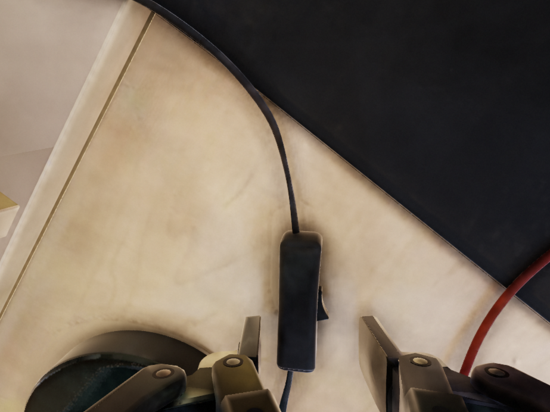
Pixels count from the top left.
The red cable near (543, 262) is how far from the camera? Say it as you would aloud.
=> Thirteen centimetres.
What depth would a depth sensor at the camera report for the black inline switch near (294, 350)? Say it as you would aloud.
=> Fifteen centimetres.
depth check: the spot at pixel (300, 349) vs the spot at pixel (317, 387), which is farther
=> The spot at pixel (317, 387).
